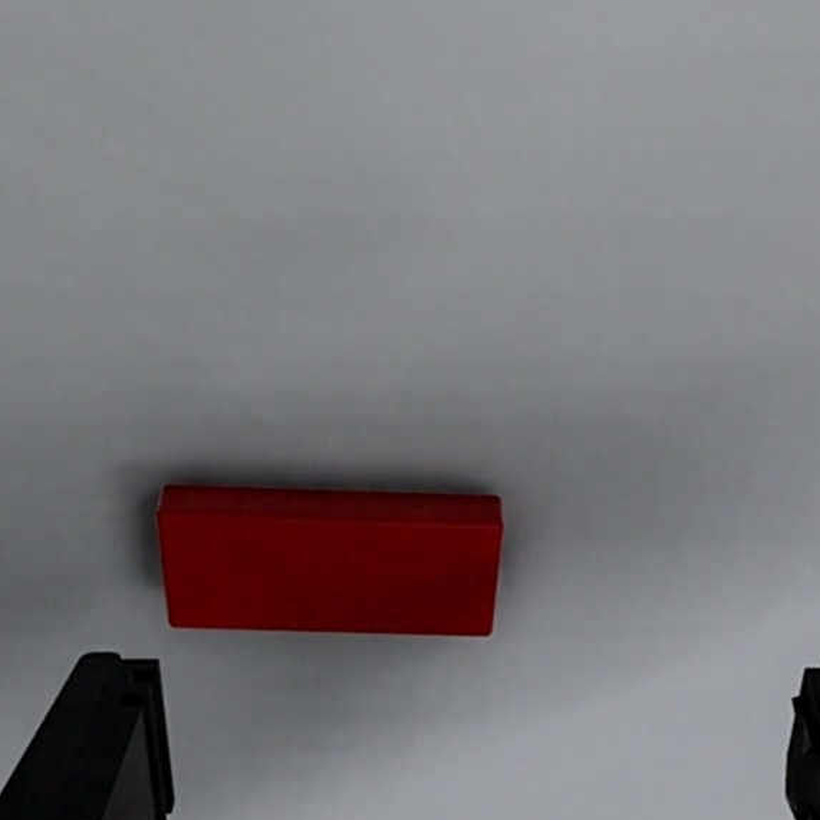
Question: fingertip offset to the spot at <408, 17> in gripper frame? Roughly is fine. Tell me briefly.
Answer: Estimate: 1 centimetre left, 6 centimetres up and 4 centimetres forward.

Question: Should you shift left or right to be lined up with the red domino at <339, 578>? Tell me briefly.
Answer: Left!

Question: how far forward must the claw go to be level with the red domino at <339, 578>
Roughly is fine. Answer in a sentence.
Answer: That'd be 4 centimetres.

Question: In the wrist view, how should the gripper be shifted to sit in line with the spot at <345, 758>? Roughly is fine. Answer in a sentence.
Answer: Move 2 centimetres left and 5 centimetres down to align with the spot at <345, 758>.

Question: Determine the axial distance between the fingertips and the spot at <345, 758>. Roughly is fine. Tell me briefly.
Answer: 6 centimetres forward.

